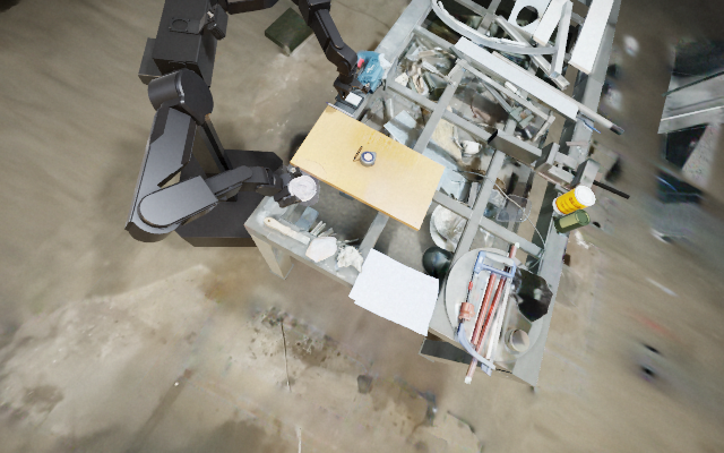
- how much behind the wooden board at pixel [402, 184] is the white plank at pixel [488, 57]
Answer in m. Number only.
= 0.38
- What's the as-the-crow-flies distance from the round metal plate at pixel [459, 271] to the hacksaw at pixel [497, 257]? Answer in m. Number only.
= 0.17
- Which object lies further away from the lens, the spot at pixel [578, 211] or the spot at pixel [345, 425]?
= spot at pixel [345, 425]
